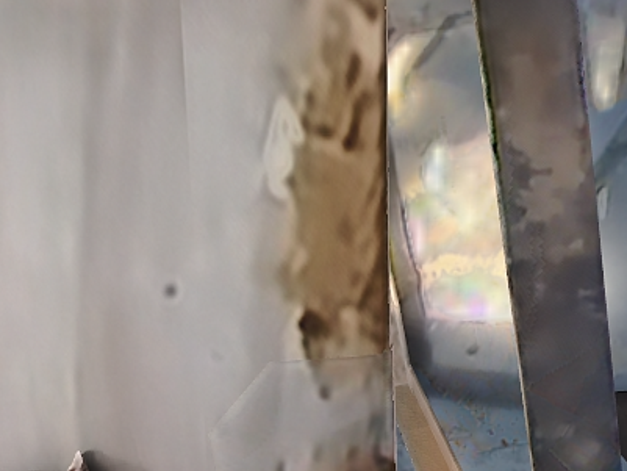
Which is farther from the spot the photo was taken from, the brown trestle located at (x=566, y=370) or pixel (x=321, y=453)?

the brown trestle located at (x=566, y=370)

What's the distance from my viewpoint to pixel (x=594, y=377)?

344 mm

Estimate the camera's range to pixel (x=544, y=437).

348 mm

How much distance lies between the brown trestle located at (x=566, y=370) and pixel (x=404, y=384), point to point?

590 mm

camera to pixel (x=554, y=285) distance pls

333 mm

